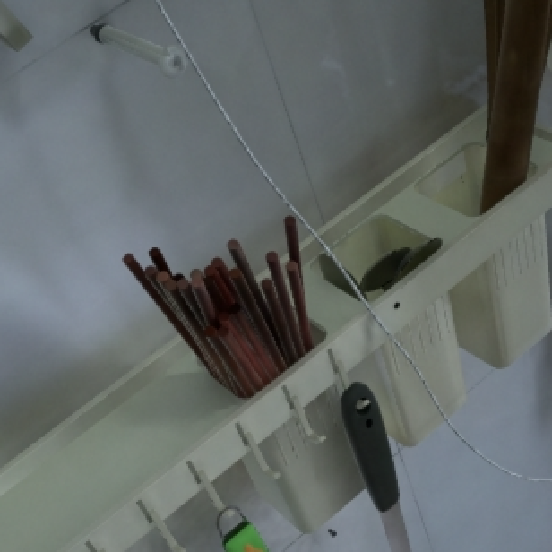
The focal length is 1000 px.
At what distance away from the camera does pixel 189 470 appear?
1.849ft

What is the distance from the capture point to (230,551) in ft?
1.943

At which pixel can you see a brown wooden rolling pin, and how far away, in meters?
(511,76), 0.610 meters

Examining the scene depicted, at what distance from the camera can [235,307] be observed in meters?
0.516

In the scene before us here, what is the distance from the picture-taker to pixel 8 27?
46.8cm

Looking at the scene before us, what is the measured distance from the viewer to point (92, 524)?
540mm

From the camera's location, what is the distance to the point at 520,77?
609 mm

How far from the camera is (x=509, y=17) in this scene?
0.590 meters

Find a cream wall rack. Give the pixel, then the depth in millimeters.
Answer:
(364, 337), 612 millimeters
